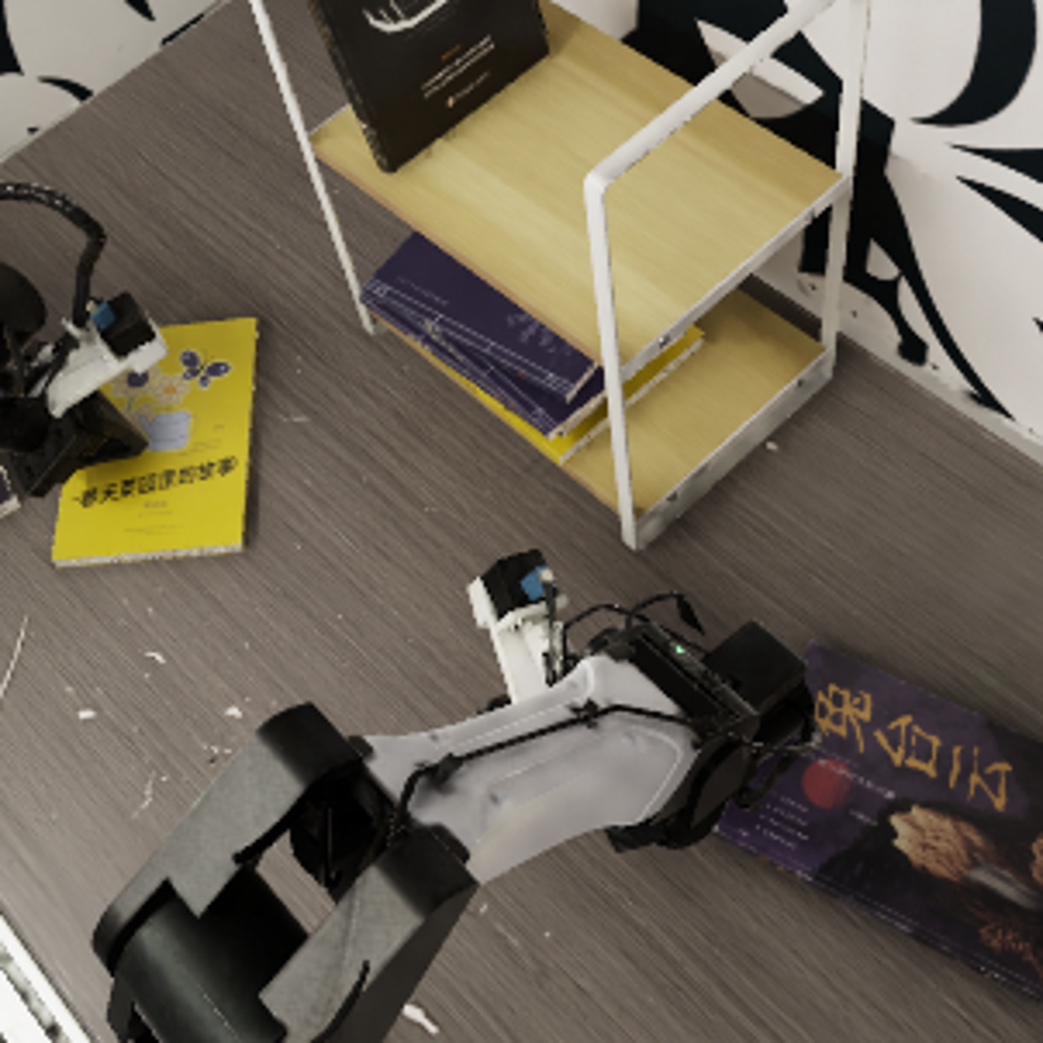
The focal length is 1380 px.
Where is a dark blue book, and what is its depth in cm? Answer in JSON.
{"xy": [499, 381], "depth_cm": 96.4}
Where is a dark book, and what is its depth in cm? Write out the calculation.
Pixel: (975, 799)
Edges: (881, 925), (984, 719)
Apparent span = sqrt((984 - 881)^2 + (925 - 719)^2) = 230 px
True span ≈ 14.6 cm
Distance = focal length * true span / apparent span = 1380 * 14.6 / 230 = 87.6 cm
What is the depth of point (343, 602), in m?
0.981
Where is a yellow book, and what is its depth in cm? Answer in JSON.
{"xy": [581, 433], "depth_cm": 96.6}
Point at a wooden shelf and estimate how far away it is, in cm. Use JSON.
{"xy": [561, 205], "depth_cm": 86.5}
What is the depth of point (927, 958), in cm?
80.4
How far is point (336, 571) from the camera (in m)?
0.995
